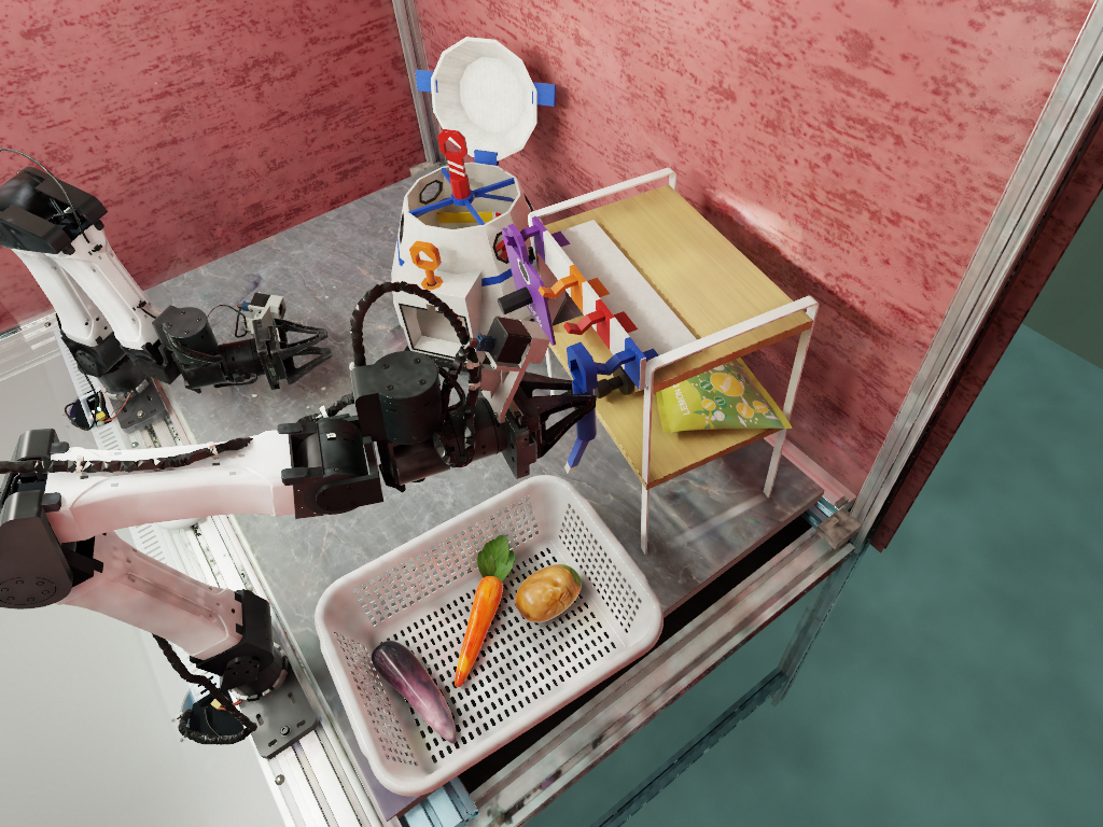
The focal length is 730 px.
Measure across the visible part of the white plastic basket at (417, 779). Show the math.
True size ~ 35.5 cm
Opposite edges: (345, 711), (614, 537)
Apparent size = sqrt((614 - 345)**2 + (711 - 537)**2) = 320 px
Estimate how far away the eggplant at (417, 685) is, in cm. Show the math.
True size ~ 13.1 cm
Opposite edges: (378, 645), (454, 723)
Apparent size = sqrt((454 - 378)**2 + (723 - 645)**2) = 109 px
Distance = focal length * true size / apparent size = 730 * 13.1 / 109 = 87.7 cm
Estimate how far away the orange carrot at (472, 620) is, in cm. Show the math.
True size ~ 17.3 cm
Opposite edges: (456, 667), (504, 535)
Apparent size = sqrt((504 - 456)**2 + (667 - 535)**2) = 140 px
Distance = focal length * true size / apparent size = 730 * 17.3 / 140 = 90.2 cm
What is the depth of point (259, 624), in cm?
80.2
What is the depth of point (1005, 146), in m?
0.62
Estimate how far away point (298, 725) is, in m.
0.86
